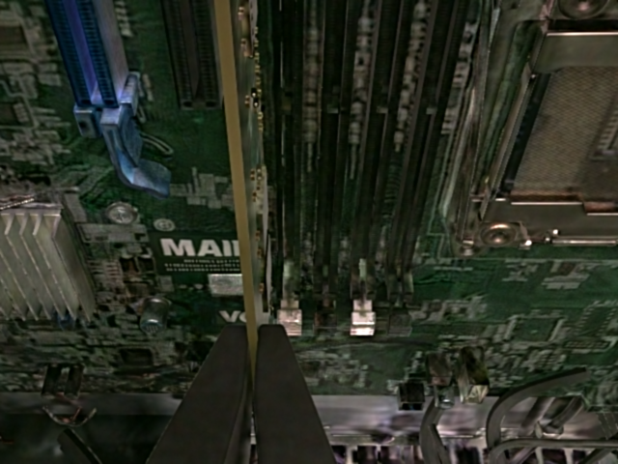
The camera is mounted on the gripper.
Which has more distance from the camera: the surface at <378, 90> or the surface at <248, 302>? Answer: the surface at <378, 90>
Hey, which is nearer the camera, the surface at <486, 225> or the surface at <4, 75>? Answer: the surface at <4, 75>
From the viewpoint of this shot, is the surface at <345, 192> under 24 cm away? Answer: yes
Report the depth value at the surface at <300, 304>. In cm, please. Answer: around 22.2 cm
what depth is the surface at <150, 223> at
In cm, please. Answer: around 19.1 cm
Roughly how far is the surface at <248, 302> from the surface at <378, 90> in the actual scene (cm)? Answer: around 6.3 cm
